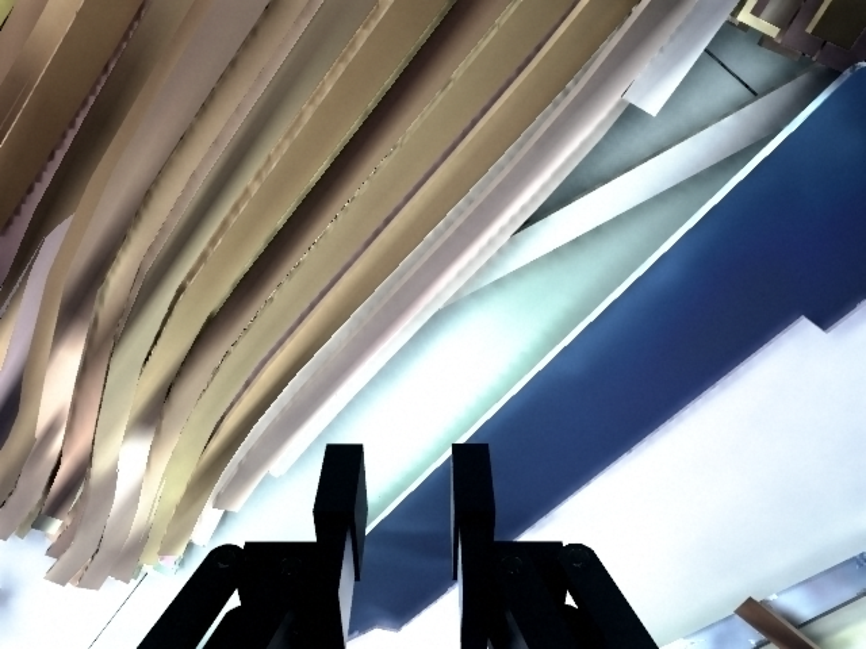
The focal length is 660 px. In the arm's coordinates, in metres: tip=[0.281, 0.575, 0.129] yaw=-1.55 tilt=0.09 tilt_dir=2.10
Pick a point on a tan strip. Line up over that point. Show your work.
Tan strip: pixel (66, 252)
Spot straight below the gripper: (432, 310)
Offset right in the image ≈ -0.090 m
Offset up in the image ≈ 0.021 m
Image right, in the arm's axes = (cos(yaw), sin(yaw)) = (cos(-1.55), sin(-1.55)) = (0.021, -1.000)
Image up, in the arm's axes = (-sin(yaw), cos(yaw)) = (1.000, 0.021)
Move = offset right × image right + offset up × image up = -0.090 × (0.021, -1.000) + 0.021 × (1.000, 0.021) = (0.019, 0.090) m
New position = tip + move = (0.281, 0.575) + (0.019, 0.090) = (0.300, 0.665) m
Length of the move = √(0.019² + 0.090²) = 0.092 m
Lined up before moving (within 0.02 m)? 0.092 ≥ 0.02, so no
